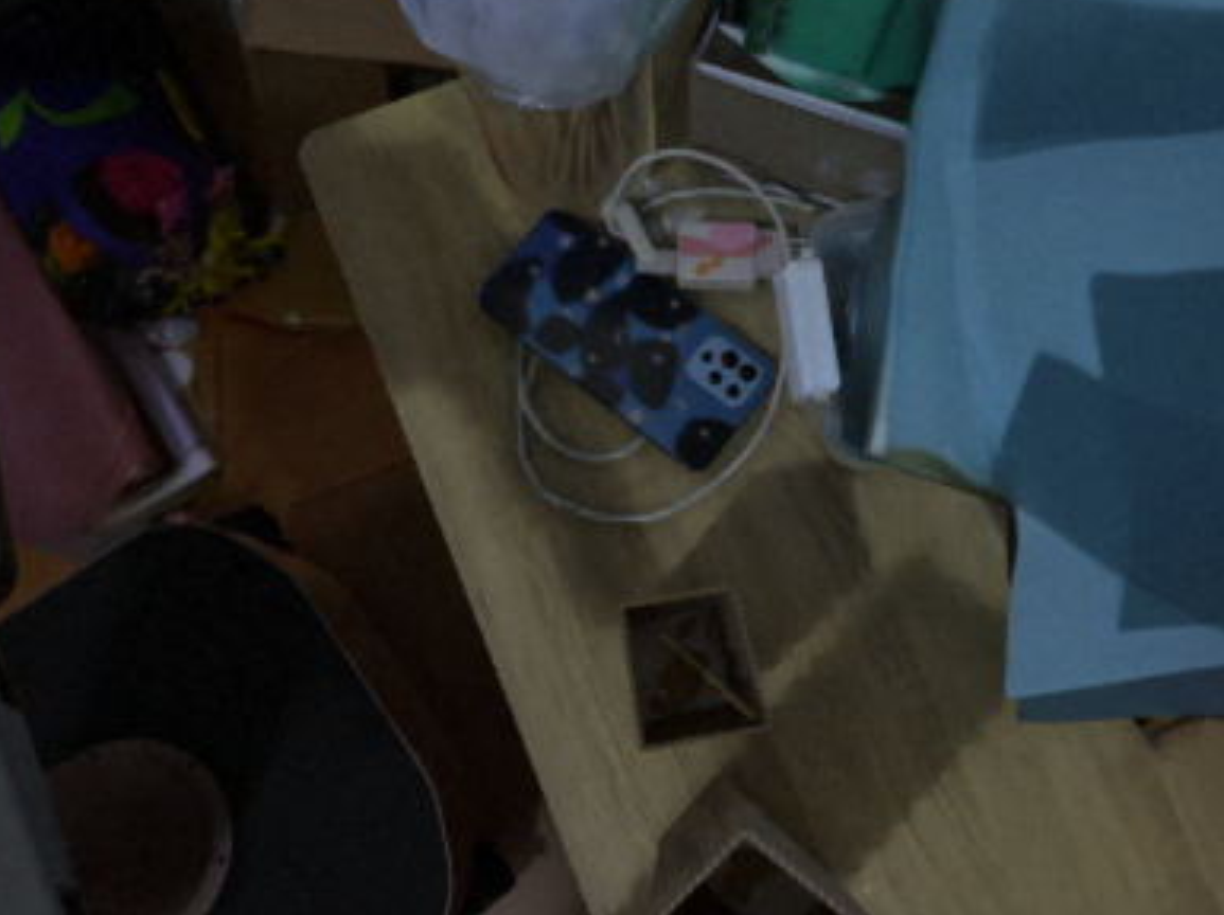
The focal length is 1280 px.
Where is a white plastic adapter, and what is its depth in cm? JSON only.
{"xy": [818, 366], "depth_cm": 64.1}
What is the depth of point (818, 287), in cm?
65.1
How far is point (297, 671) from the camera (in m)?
1.199
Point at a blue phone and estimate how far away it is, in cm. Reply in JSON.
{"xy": [589, 328], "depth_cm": 75.0}
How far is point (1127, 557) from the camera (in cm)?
63.9
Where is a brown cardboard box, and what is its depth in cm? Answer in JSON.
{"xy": [716, 633], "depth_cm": 72.8}
